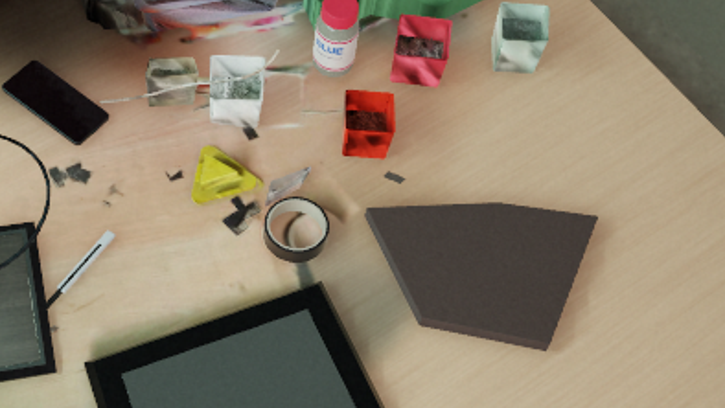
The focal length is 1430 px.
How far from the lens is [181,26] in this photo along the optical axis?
7.069 feet

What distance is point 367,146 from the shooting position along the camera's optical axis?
204.8 cm

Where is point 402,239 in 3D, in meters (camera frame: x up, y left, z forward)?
(-0.050, -0.055, 1.983)

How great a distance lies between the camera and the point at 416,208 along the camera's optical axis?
2012 millimetres

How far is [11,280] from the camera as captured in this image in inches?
74.61

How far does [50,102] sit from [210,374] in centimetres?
48.6

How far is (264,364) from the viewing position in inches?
73.37

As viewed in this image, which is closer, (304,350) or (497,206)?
(304,350)

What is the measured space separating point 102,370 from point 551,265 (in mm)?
630

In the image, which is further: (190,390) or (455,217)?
(455,217)

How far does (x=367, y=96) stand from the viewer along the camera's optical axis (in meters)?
2.058

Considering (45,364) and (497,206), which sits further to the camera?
(497,206)

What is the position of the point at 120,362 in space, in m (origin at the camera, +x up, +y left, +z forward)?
(-0.205, 0.311, 1.841)

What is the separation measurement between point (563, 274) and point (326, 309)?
13.32 inches

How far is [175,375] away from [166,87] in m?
0.437

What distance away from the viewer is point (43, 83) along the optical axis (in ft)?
6.772

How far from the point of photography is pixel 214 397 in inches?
72.09
